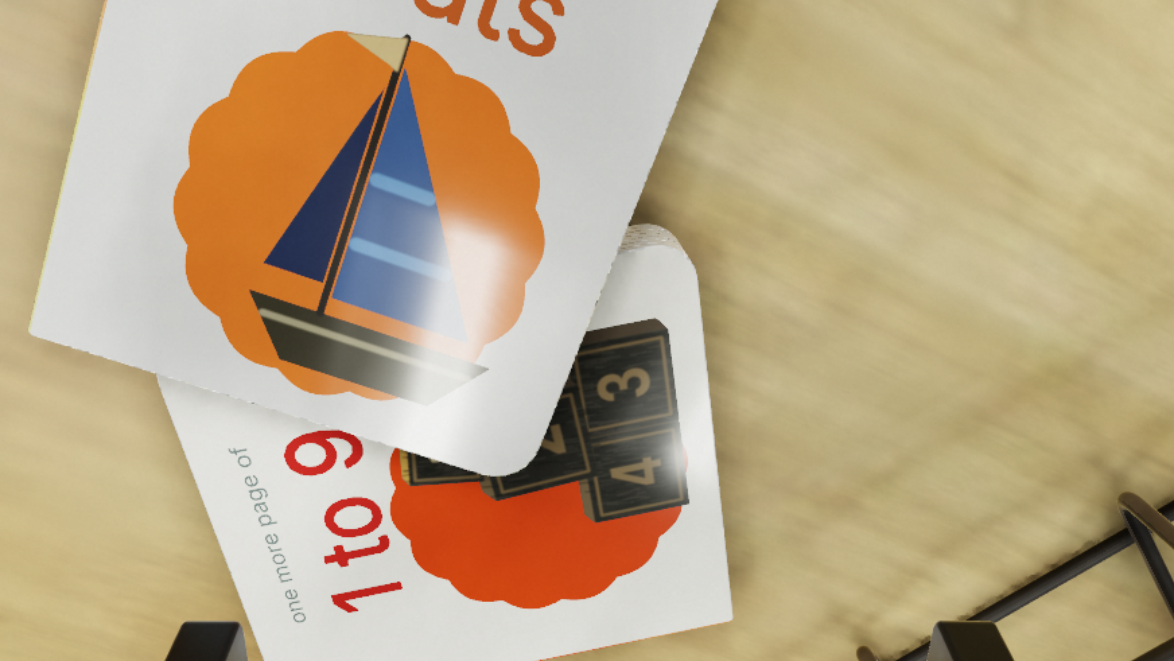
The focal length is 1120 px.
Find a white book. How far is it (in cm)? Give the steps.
Position in the image: (360, 82)
Edge pixels: (102, 8), (647, 176)
Size in pixels = sqrt((647 - 102)^2 + (176 - 8)^2) = 570 px
Physical size: about 8.7 cm
Depth = focal length * physical size / size in pixels = 1120 * 8.7 / 570 = 17.1 cm
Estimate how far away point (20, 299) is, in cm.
20.4
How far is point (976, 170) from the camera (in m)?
0.213
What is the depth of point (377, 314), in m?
0.187
